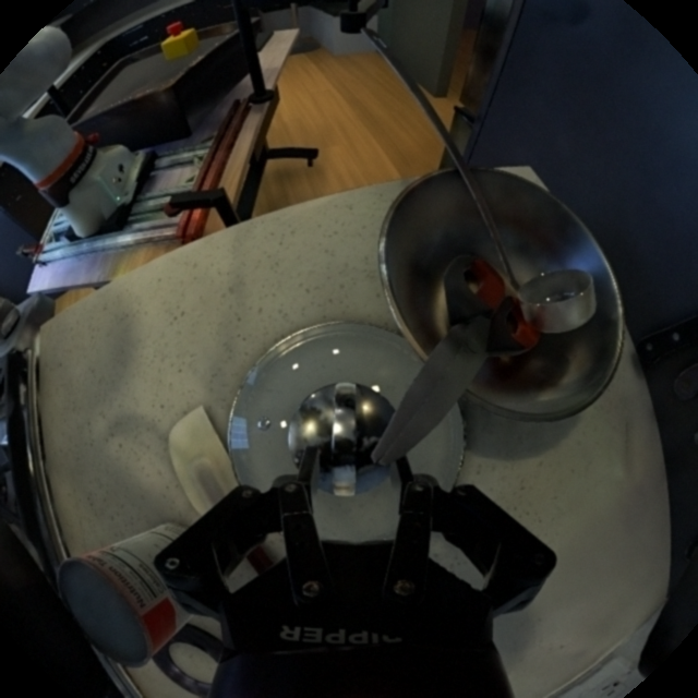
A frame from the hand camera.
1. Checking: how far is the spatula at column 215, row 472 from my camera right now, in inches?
8.0 inches
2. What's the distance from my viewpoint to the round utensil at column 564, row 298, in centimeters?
21.7 centimeters
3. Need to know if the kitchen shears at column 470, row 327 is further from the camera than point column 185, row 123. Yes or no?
no
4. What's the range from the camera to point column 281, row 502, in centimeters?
11.2 centimeters
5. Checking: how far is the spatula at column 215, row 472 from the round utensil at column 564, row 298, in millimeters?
319 millimeters
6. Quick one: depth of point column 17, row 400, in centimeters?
19.3 centimeters
